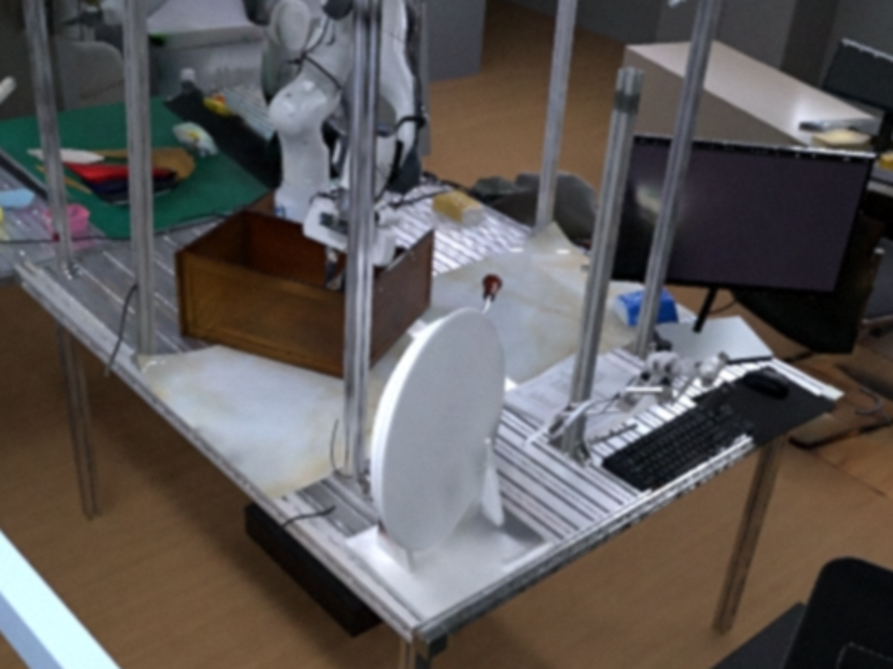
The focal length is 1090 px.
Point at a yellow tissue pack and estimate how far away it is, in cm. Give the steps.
Pixel: (448, 204)
Endpoints: (434, 196), (483, 220)
Size in the image = √((483 - 434)² + (220 - 196)²) = 55 px
Real size ≈ 14.7 cm
Depth = focal length × real size / size in the image = 1090 × 14.7 / 55 = 291.3 cm
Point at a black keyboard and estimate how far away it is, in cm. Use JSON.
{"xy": [664, 444], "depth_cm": 213.7}
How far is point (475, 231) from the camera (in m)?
2.942
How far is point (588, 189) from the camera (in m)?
3.814
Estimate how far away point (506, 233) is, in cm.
293.8
